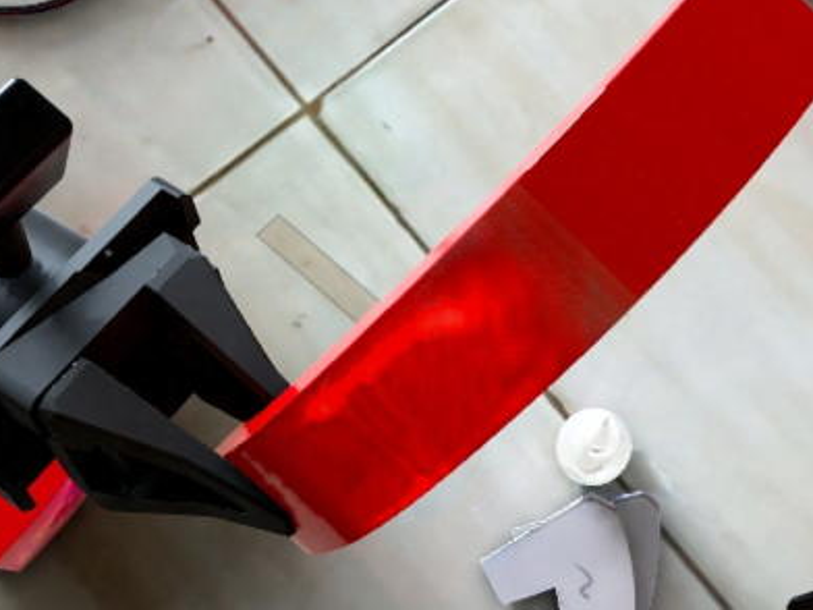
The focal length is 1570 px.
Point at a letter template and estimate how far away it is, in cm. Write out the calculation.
Position in the image: (592, 550)
Edge pixels: (495, 550), (630, 550)
Apparent size = 630 - 495 = 135 px
Actual size: about 6.1 cm
Depth = focal length * actual size / apparent size = 1570 * 6.1 / 135 = 70.9 cm
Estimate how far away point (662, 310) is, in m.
0.74
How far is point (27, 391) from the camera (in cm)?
46.1
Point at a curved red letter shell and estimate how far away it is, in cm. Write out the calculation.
Position in the image: (378, 399)
Edge pixels: (288, 511), (806, 3)
Apparent size = sqrt((806 - 288)^2 + (511 - 3)^2) = 726 px
Actual size: about 20.1 cm
Depth = focal length * actual size / apparent size = 1570 * 20.1 / 726 = 43.5 cm
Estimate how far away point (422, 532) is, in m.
0.72
